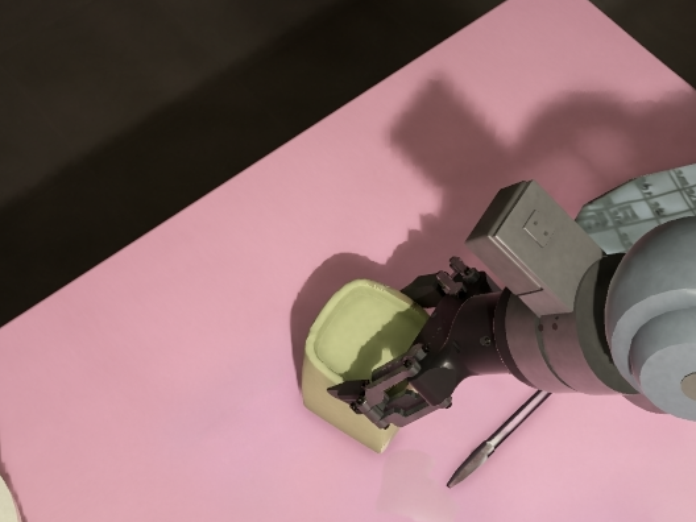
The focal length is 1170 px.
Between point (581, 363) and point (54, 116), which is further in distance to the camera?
point (54, 116)

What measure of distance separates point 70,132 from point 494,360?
1.325 meters

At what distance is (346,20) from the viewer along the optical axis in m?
2.000

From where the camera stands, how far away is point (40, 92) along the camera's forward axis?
190.3cm

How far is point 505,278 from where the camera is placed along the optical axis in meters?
0.615

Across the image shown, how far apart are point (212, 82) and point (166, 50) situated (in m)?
0.106

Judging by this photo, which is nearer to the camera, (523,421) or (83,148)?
(523,421)

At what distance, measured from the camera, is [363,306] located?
830mm

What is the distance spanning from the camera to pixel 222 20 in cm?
199.3

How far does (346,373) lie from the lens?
804 millimetres

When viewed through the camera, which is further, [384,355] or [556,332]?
[384,355]

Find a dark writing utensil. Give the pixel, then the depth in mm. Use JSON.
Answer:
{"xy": [464, 468], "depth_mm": 852}

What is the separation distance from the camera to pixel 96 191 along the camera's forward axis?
1809 millimetres

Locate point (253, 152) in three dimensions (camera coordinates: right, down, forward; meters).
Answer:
(-0.150, -0.174, 1.856)

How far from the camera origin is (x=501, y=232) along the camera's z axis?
1.938 ft

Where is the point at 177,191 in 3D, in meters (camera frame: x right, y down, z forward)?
(-0.267, -0.108, 1.814)

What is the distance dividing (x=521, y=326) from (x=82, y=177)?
130.3 centimetres

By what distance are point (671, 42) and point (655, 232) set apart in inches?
59.57
